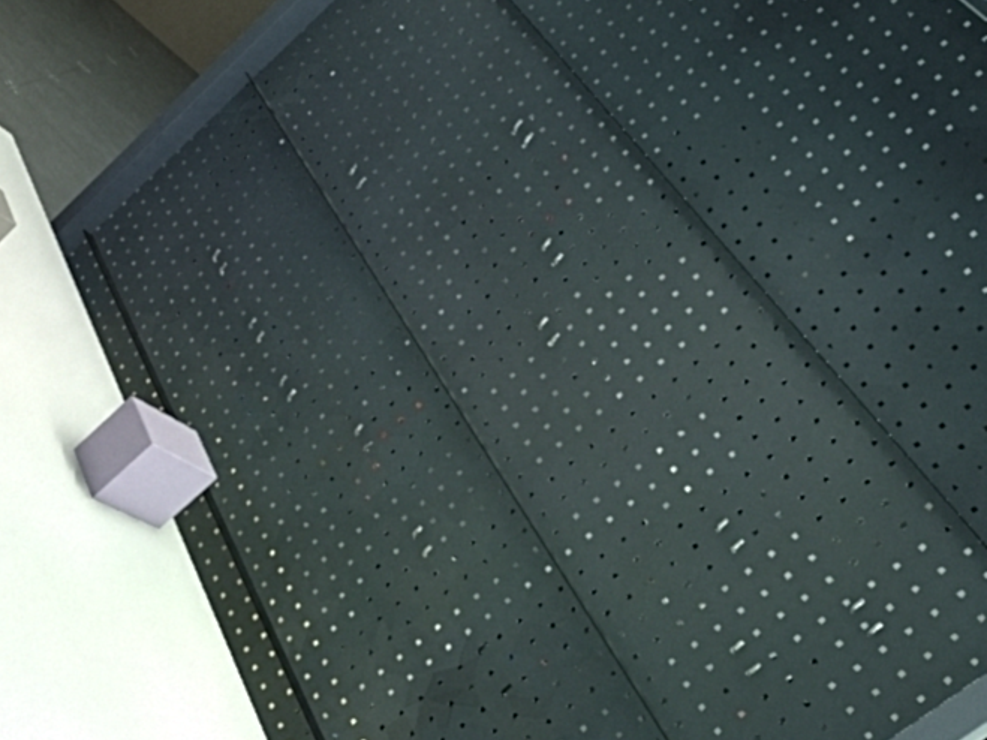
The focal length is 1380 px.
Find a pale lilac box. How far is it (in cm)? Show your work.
Pixel: (140, 468)
Edge pixels: (103, 421), (183, 507)
Size in pixels = √((183 − 103)² + (507 − 421)²) = 117 px
Real size ≈ 11.0 cm
Distance from the camera = focal length × real size ÷ size in pixels = 1380 × 11.0 ÷ 117 = 129.7 cm
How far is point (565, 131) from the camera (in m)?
1.462
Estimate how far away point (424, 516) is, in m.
1.400
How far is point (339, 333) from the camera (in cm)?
154.2
